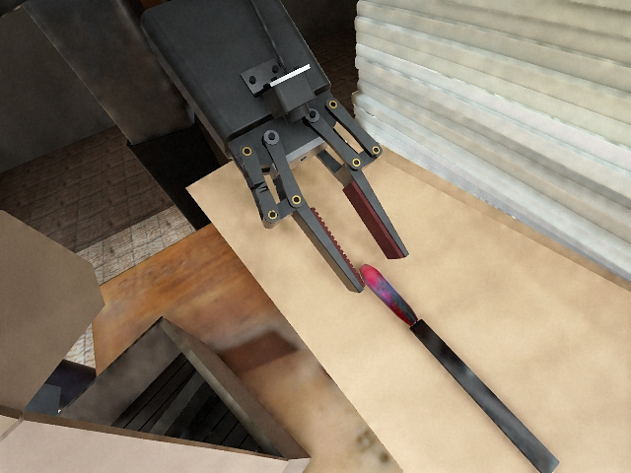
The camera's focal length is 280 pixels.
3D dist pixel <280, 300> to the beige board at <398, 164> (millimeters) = 212
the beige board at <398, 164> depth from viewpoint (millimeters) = 333
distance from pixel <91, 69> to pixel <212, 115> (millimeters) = 492
